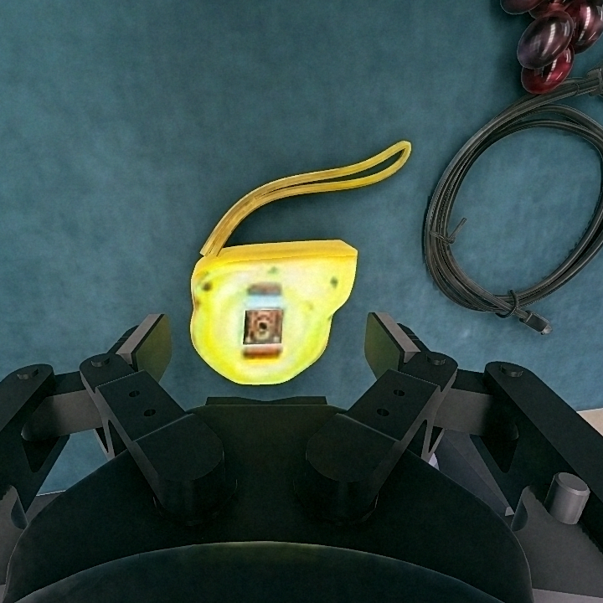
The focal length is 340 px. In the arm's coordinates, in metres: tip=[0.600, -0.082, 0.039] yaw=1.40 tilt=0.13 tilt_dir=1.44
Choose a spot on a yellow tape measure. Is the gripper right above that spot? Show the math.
Yellow tape measure: at (293, 289)
Going straight down, the gripper lands at: (266, 324)
Error right in the image ≈ 0.012 m
Error up in the image ≈ 0.016 m
Image right, in the arm's axes = (cos(yaw), sin(yaw)) = (cos(1.40), sin(1.40)) = (0.170, 0.985)
Image up, in the arm's axes = (-sin(yaw), cos(yaw)) = (-0.985, 0.170)
Move = error right × image right + error up × image up = 0.012 × (0.170, 0.985) + 0.016 × (-0.985, 0.170) = (-0.014, 0.015) m
Goal = tip + move = (0.600, -0.082) + (-0.014, 0.015) = (0.586, -0.067) m
Distance to move = √((-0.014)² + 0.015²) = 0.021 m
Lined up (within 0.02 m)? 0.021 ≥ 0.02, so no
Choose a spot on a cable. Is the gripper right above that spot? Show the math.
Cable: at (591, 82)
Going straight down, the gripper lands at: (266, 324)
Error right in the image ≈ 0.151 m
Error up in the image ≈ 0.101 m
Image right, in the arm's axes = (cos(yaw), sin(yaw)) = (cos(1.40), sin(1.40)) = (0.170, 0.985)
Image up, in the arm's axes = (-sin(yaw), cos(yaw)) = (-0.985, 0.170)
Move = error right × image right + error up × image up = 0.151 × (0.170, 0.985) + 0.101 × (-0.985, 0.170) = (-0.074, 0.166) m
Goal = tip + move = (0.600, -0.082) + (-0.074, 0.166) = (0.526, 0.084) m
Distance to move = √((-0.074)² + 0.166²) = 0.182 m
Lined up (within 0.02 m)? 0.182 ≥ 0.02, so no
